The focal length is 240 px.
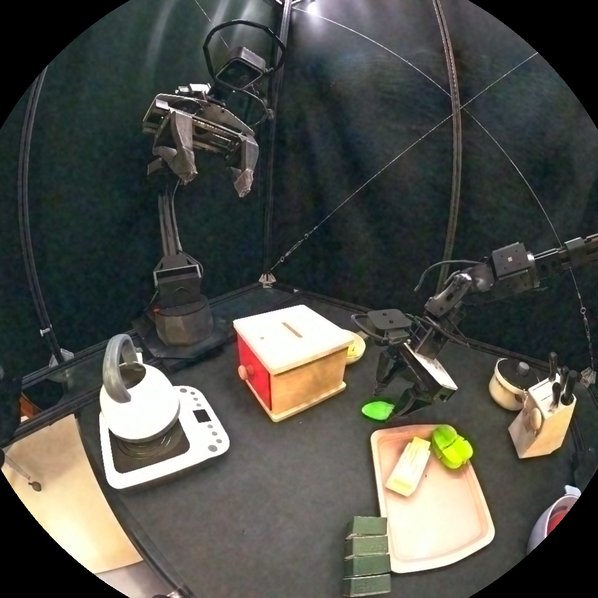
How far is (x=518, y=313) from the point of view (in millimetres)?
435

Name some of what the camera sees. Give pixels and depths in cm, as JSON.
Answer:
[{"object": "wooden drawer box", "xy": [301, 358], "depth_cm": 30.9}, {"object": "green leaf-shaped toy", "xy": [378, 414], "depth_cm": 34.3}, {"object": "pot lid", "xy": [523, 375], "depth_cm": 29.9}, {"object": "white toy kettle", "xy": [145, 417], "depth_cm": 22.3}, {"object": "toy cooker", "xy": [180, 450], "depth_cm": 22.7}]

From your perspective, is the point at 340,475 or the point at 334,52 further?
the point at 334,52

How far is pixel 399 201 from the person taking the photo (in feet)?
1.827

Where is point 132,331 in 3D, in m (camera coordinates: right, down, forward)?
(-0.428, 0.083, 0.502)

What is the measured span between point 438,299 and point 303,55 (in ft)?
2.985

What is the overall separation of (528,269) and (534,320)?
454 millimetres

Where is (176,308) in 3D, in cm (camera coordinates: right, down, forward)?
(-25.4, 2.0, 44.7)

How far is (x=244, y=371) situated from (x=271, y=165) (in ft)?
2.205

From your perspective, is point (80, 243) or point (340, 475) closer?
point (340, 475)

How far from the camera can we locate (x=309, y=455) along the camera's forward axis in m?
0.275

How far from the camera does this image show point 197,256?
2.103 ft

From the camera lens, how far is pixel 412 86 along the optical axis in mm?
405

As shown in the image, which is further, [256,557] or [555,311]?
[555,311]

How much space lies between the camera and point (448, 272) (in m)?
0.534

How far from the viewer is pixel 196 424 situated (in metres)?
0.274

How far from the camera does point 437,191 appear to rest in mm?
488

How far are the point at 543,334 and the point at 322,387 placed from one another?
0.631 metres
